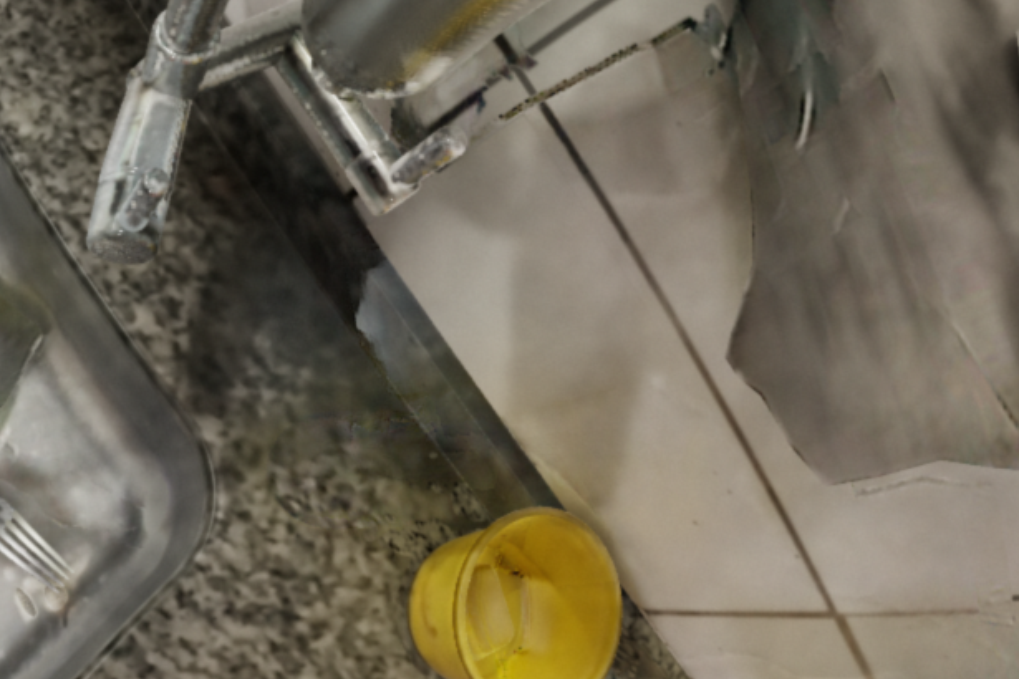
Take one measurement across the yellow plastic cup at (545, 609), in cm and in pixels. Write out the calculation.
Real span ~ 12.8 cm
Endpoints: (425, 665), (617, 576)
Span in pixels = sqrt((617 - 425)**2 + (665 - 576)**2) = 212 px
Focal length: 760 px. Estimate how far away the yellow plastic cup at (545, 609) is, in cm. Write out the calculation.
Distance = focal length * real span / span in pixels = 760 * 12.8 / 212 = 45.9 cm
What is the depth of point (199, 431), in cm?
37.6
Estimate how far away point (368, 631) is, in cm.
43.1
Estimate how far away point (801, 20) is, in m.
0.196
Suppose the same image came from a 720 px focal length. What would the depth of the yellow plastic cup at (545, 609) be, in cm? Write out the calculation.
Distance = focal length * real span / span in pixels = 720 * 12.8 / 212 = 43.5 cm
